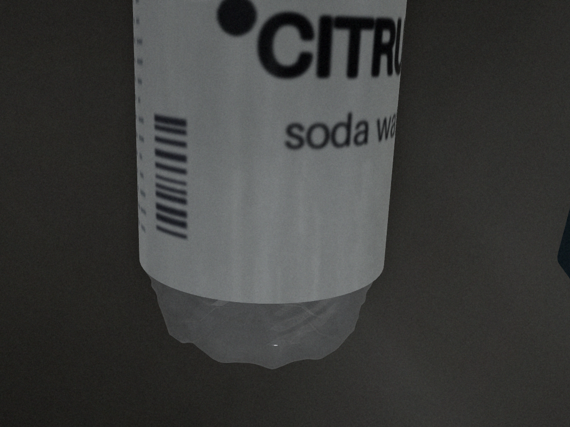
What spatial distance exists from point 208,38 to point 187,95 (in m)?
0.012

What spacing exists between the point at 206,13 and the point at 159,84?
0.018 m

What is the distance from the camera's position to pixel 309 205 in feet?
0.427

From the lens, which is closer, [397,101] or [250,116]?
[250,116]

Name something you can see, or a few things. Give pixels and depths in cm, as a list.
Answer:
- citrus soda water cup [219,126]: 12.5 cm

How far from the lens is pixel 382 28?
0.129 m

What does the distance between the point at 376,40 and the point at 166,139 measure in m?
0.046

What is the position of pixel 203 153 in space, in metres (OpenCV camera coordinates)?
(-0.016, -0.012, 0.128)

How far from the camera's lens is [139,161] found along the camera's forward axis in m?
0.145

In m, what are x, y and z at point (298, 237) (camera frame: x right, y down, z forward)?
(0.003, 0.005, 0.131)

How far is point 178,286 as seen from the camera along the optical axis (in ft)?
0.456

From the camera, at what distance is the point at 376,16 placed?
0.127 meters

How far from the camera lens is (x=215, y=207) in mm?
130

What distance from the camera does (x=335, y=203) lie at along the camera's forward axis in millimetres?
133

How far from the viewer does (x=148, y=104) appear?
135 millimetres

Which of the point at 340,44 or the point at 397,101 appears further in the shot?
the point at 397,101
